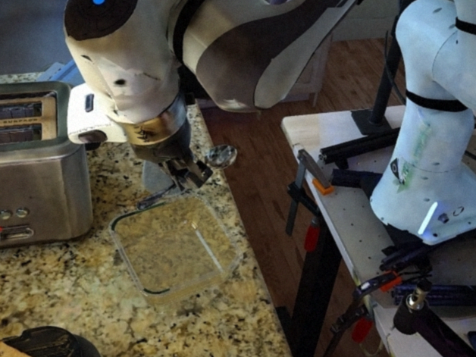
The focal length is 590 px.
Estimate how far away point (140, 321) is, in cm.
83.6
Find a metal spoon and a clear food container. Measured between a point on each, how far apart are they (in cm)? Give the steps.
Metal spoon: pixel (218, 154), depth ≈ 88.2 cm
Clear food container: pixel (176, 265), depth ≈ 90.7 cm
Offset in the image plane ≈ 18.4 cm
Depth offset = 90.7 - 88.2 = 2.5 cm
Distance = √(offset in the image plane² + depth offset²) = √(18.4² + 2.5²) = 18.6 cm
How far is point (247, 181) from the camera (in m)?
2.39
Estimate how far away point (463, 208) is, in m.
1.06
